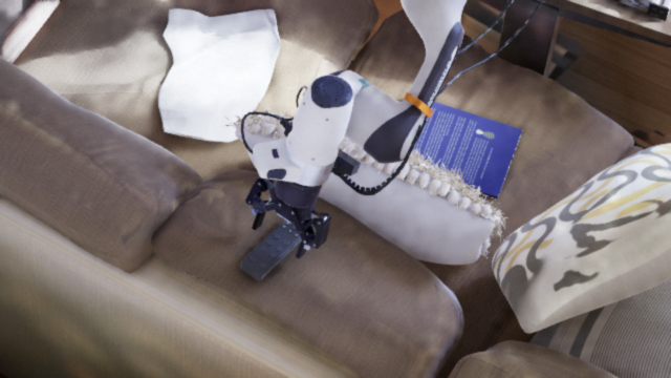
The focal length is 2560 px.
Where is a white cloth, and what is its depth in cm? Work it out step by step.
Location: (214, 85)
Edges: (170, 70), (271, 77)
Span in pixels = √((271 − 170)² + (77 − 70)²) = 101 px
Physical span ≈ 19.7 cm
Depth = focal length × physical span / span in pixels = 2560 × 19.7 / 101 = 499.3 cm
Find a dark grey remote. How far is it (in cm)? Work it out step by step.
Location: (282, 247)
Edges: (263, 241), (281, 260)
Span in pixels = √((281 − 263)² + (260 − 241)²) = 26 px
Physical span ≈ 4.6 cm
Depth = focal length × physical span / span in pixels = 2560 × 4.6 / 26 = 452.9 cm
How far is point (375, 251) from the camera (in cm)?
444.7
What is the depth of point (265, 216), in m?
4.430
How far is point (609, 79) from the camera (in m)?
5.562
